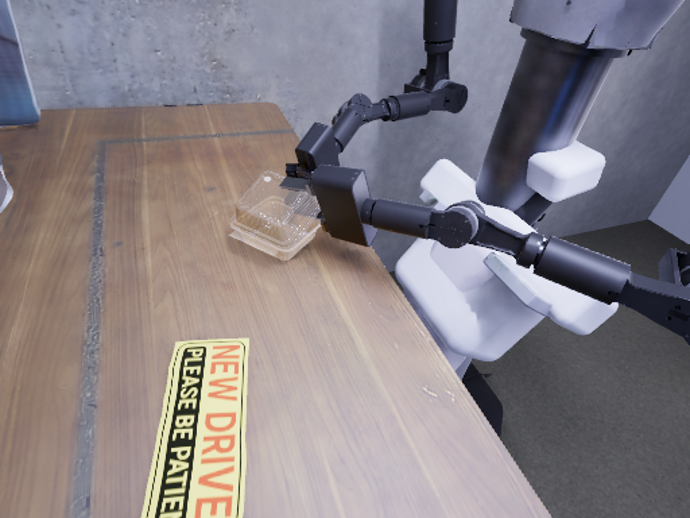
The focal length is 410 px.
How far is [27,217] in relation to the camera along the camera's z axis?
74.5 centimetres

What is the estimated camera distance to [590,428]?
1.51m

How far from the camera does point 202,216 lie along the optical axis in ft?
2.64

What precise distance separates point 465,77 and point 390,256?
2.780 feet

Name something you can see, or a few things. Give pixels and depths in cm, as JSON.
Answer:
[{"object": "clear clamshell container", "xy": [268, 228], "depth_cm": 67.1}]

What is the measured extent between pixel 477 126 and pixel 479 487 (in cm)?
153.8

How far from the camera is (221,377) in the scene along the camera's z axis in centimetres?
53.2

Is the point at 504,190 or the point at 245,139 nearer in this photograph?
the point at 504,190

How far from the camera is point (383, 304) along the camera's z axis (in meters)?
0.67

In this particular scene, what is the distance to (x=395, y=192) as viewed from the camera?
1.75 meters

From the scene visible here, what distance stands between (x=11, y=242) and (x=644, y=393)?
210.6 centimetres

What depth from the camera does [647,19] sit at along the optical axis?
632mm

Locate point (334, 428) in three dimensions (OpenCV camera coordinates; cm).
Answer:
(-1.2, 20.8, 50.0)

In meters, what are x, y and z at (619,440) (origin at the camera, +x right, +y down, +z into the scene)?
(0.998, 0.659, 1.481)

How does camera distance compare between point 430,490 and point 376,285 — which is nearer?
point 430,490

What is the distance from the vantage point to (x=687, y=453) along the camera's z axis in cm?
146.9

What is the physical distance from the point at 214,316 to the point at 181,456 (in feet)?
0.69

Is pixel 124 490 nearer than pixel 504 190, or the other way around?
pixel 124 490
